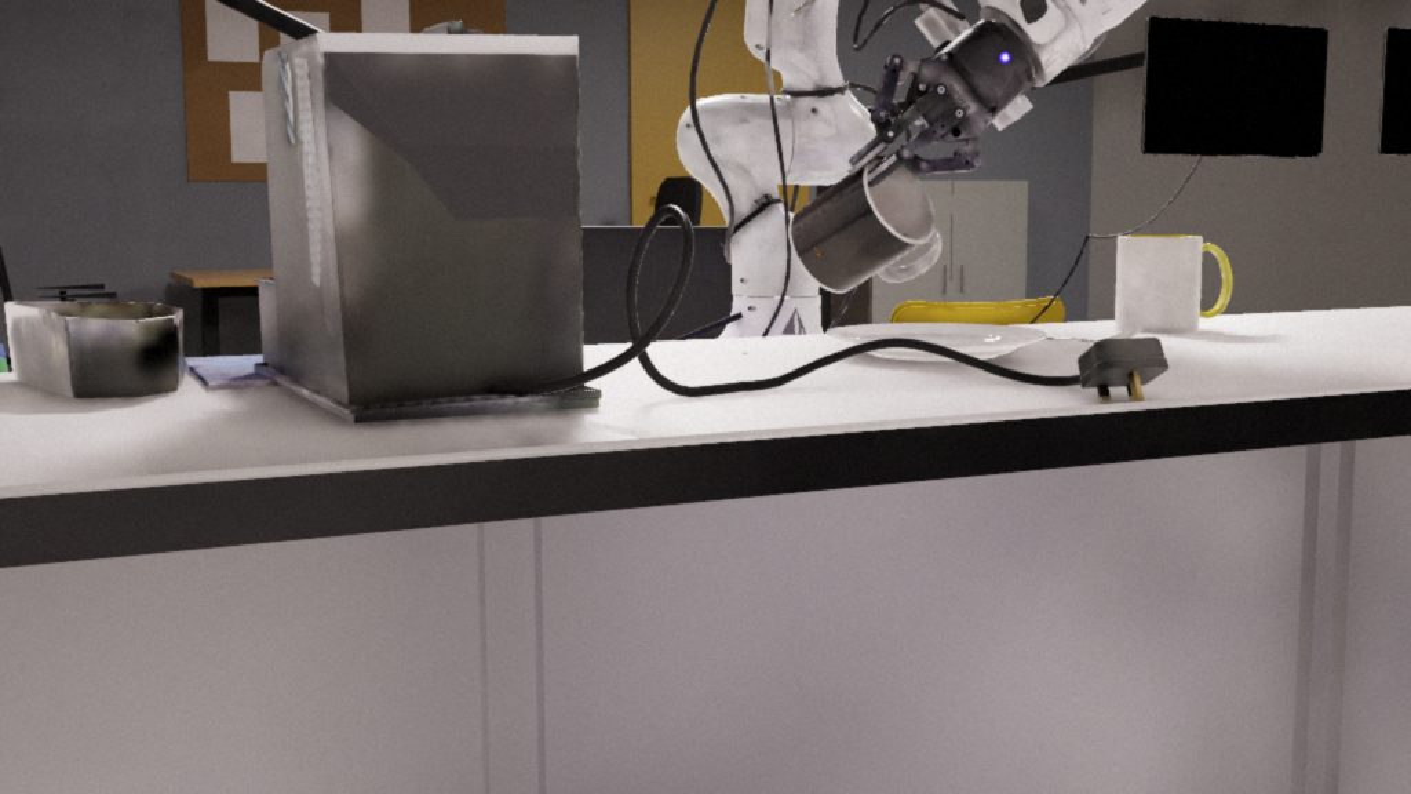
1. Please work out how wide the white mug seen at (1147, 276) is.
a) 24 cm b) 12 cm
b)
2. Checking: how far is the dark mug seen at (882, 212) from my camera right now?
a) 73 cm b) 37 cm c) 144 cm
c)
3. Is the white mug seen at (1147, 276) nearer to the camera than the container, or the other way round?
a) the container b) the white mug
a)
